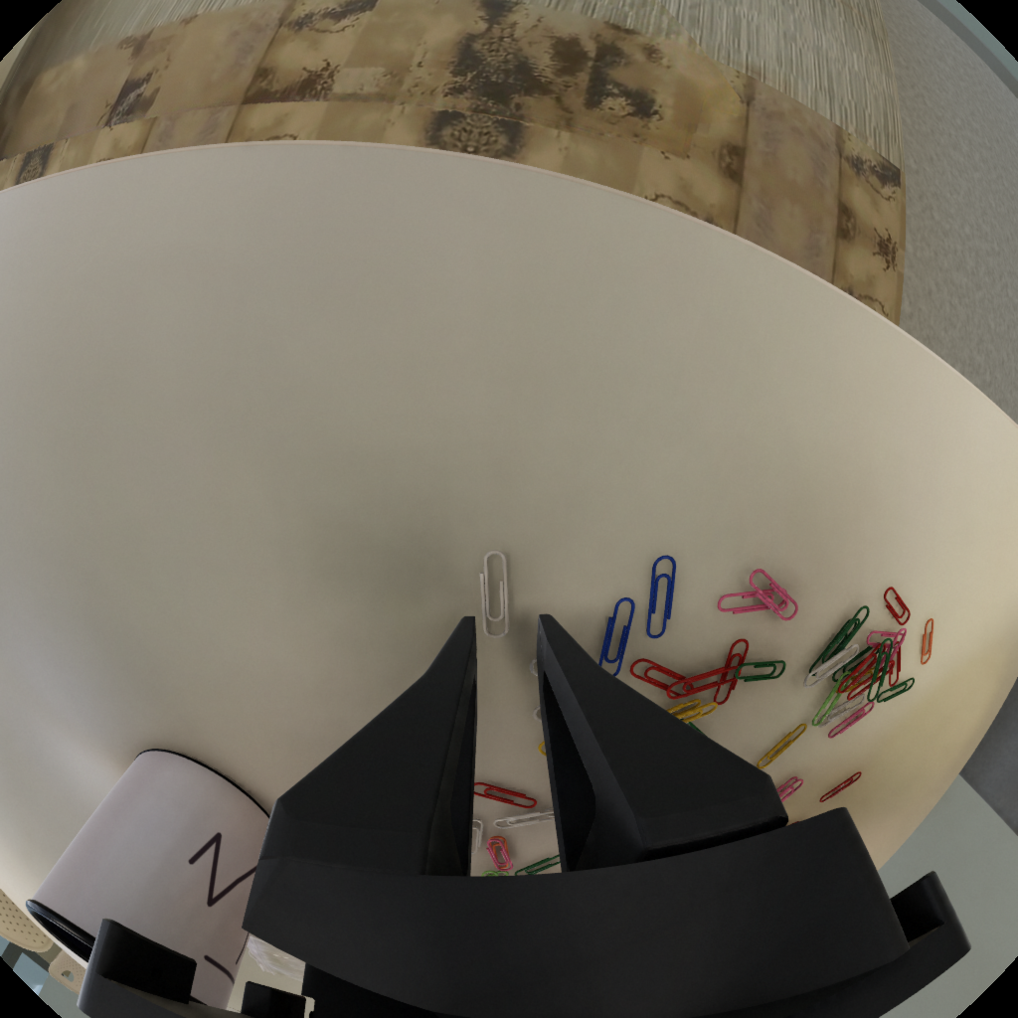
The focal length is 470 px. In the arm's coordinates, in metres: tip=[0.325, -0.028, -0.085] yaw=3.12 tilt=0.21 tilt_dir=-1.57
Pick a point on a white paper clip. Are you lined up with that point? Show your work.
White paper clip: at (483, 582)
Going straight down, the gripper lands at: (505, 611)
Gap right in the image ≈ -0.006 m
Gap up in the image ≈ 0.009 m
Image right, in the arm's axes = (cos(yaw), sin(yaw)) = (cos(3.12), sin(3.12)) = (-1.000, 0.022)
Image up, in the arm's axes = (-sin(yaw), cos(yaw)) = (-0.022, -1.000)
Move = gap right × image right + gap up × image up = -0.006 × (-1.000, 0.022) + 0.009 × (-0.022, -1.000) = (0.006, -0.009) m
New position = tip + move = (0.325, -0.028) + (0.006, -0.009) = (0.331, -0.037) m
Length of the move = √(0.006² + (-0.009)²) = 0.011 m
Lined up (within 0.02 m)? 0.011 < 0.02, so yes
